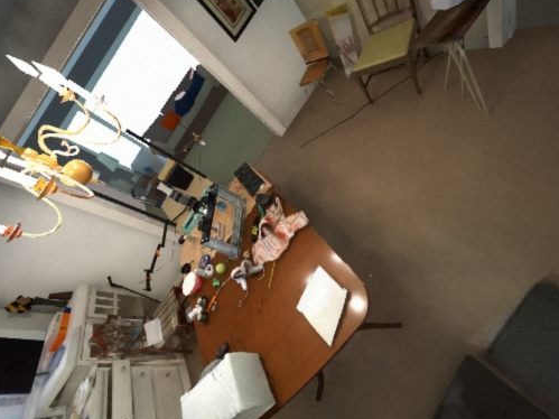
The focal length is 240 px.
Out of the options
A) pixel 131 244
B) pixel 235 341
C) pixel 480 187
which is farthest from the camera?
pixel 131 244

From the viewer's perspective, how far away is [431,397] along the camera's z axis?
124.6 centimetres

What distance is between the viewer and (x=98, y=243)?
2660mm

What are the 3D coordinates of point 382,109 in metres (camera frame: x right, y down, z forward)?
(1.000, -0.975, 2.279)

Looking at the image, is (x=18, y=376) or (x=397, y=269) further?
(x=18, y=376)

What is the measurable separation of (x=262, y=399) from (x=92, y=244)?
2643mm

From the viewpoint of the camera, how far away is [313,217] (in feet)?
7.510

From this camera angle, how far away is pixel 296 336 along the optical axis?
1.069 m

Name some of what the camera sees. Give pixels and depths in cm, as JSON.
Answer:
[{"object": "plywood chair", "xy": [315, 75], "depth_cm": 262.4}, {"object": "black keyboard", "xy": [259, 184], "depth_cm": 173.5}, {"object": "metal frame rack", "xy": [217, 247], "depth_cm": 145.2}, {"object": "white toaster oven", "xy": [226, 378], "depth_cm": 96.0}, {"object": "black tub", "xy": [179, 175], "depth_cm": 263.4}, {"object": "white paper sheet", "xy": [320, 305], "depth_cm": 104.9}]

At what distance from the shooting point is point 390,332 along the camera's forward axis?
4.879 ft

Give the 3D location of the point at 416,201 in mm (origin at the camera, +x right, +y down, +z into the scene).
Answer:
(996, -63, 1713)

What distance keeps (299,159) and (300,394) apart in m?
2.208

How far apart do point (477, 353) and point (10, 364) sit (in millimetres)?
3307

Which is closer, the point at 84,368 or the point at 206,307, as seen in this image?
the point at 206,307

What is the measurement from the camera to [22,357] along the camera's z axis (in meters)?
2.017

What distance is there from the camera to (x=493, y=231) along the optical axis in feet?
4.448

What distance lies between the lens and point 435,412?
1.214 metres

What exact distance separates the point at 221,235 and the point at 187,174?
1.473 metres
